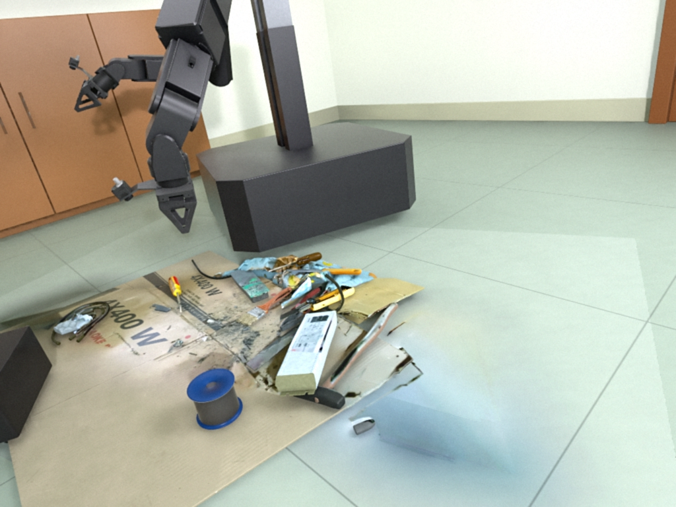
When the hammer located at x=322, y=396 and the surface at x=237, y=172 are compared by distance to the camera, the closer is the hammer located at x=322, y=396.
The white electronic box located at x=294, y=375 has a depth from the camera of 71.3 centimeters.
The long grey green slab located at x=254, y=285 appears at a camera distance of 109.4 centimeters.
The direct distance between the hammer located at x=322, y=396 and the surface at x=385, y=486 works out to 17.1 centimeters.
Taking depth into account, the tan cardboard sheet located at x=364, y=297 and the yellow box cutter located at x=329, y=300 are 7.6 centimeters apart.
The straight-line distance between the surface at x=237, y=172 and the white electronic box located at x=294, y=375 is 70.9 centimeters.
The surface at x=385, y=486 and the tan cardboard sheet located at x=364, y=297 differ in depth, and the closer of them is the surface at x=385, y=486.
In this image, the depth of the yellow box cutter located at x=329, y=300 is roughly 97.0 centimeters.
